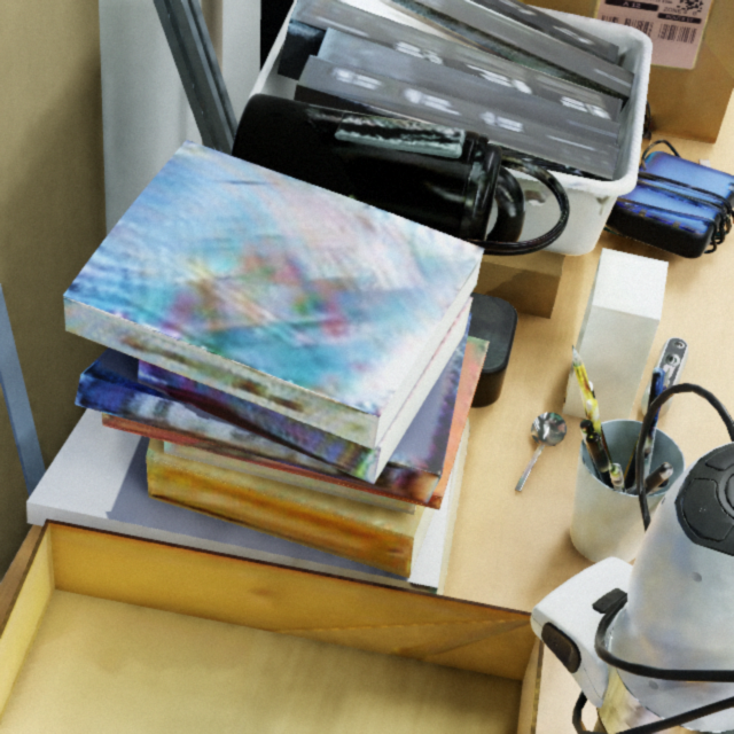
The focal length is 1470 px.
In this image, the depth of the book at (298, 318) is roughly 36.6 inches.
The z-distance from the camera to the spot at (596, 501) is 41.8 inches.
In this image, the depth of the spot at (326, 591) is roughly 39.1 inches.
